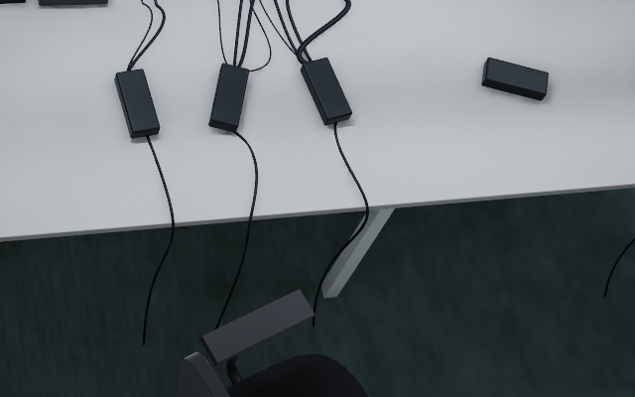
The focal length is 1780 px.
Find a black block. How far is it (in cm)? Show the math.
Position in the image: (517, 78)
Endpoints: (483, 70), (546, 87)
Span in the image = √((546 − 483)² + (87 − 70)²) = 65 px
Actual span ≈ 16.3 cm
Depth = focal length × actual span ÷ span in the image = 1780 × 16.3 ÷ 65 = 446.4 cm
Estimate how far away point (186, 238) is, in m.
4.825
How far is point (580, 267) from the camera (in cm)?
507.2
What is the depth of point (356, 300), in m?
4.866
